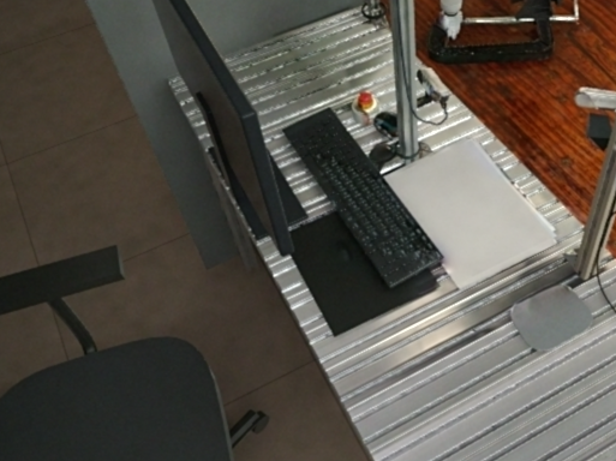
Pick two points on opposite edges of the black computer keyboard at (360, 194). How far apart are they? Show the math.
Physical size ~ 11.3 cm
Endpoints: (337, 211), (384, 178)
Size in pixels = sqrt((384 - 337)**2 + (211 - 178)**2) = 57 px
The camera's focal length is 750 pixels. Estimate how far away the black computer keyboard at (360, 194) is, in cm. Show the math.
Distance = focal length * physical size / size in pixels = 750 * 11.3 / 57 = 148.7 cm
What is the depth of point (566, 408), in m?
1.203
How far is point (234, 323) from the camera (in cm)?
216.7
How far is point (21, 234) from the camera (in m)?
2.377
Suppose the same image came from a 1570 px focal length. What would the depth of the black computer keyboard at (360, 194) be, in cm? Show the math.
Distance = focal length * physical size / size in pixels = 1570 * 11.3 / 57 = 311.2 cm
